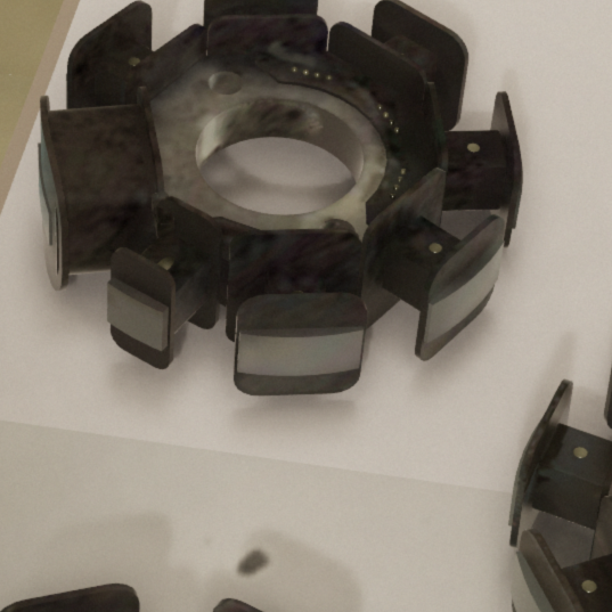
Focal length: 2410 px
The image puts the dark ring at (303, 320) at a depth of 39.6 centimetres.
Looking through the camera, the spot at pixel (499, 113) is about 43.1 centimetres away.
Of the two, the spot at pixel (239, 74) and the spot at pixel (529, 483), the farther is the spot at pixel (239, 74).
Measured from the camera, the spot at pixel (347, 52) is 44.0 centimetres away.
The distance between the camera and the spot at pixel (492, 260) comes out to 41.2 centimetres.
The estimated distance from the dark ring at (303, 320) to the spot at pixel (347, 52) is 6.6 centimetres.
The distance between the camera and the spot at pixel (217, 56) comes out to 44.2 centimetres.
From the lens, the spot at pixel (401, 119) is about 43.2 centimetres away.
